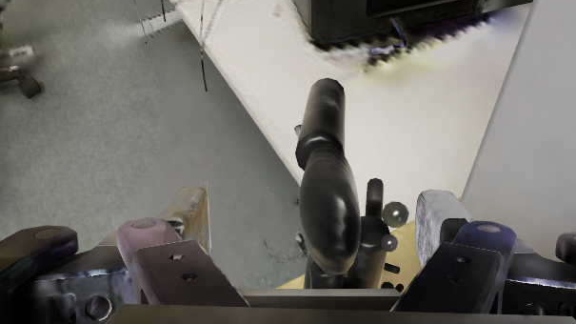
Q1. Where is the spot at <527, 106> relative to my fingertips, in my own frame? Report lengths in cm.
A1. 7.9 centimetres right, 2.9 centimetres up and 3.6 centimetres forward.

Q2. Where is the spot at <528, 34> relative to my fingertips, in my own frame? Report lengths in cm.
A2. 7.3 centimetres right, 5.4 centimetres up and 2.6 centimetres forward.

Q3. Where is the spot at <311, 112> relative to my fingertips, in my own frame? Report lengths in cm.
A3. 0.0 centimetres right, 2.5 centimetres up and 4.2 centimetres forward.

